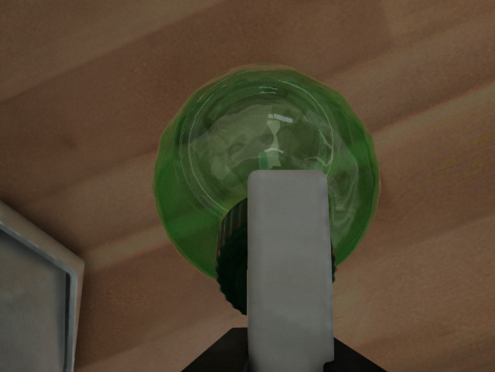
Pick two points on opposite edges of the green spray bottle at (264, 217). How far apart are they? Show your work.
Actual span ≈ 7.3 cm
Opposite edges: (151, 185), (359, 245)
Span in the image = sqrt((359 - 151)^2 + (245 - 185)^2) = 216 px
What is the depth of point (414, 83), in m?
0.259
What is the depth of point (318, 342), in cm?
9.2
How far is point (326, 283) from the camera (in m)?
0.094
